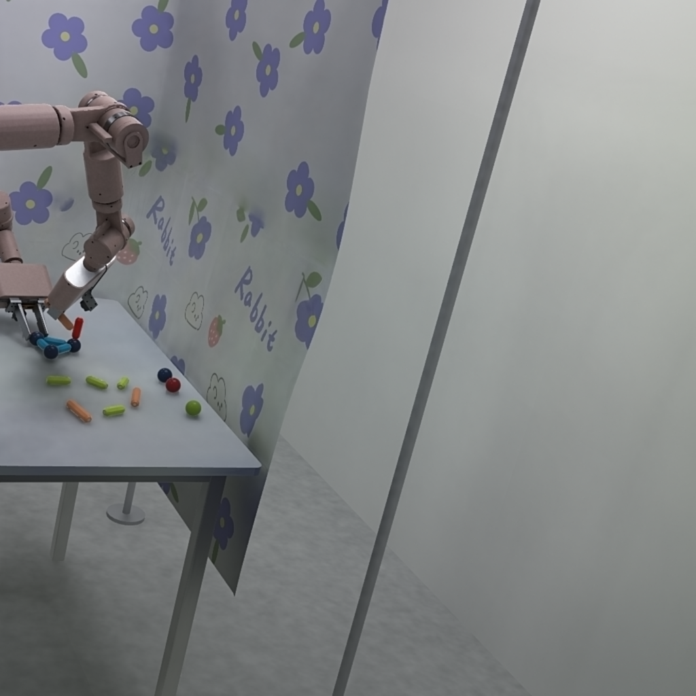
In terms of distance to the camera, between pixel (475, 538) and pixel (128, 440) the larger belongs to pixel (475, 538).
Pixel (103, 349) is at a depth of 2.56 m.
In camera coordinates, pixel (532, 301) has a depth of 3.07 m.
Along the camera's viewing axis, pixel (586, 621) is 2.80 m out.
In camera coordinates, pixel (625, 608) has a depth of 2.69 m.
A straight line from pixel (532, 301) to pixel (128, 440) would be 1.39 m long.
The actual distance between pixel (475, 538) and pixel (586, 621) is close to 0.50 m.
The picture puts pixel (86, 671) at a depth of 2.59 m.
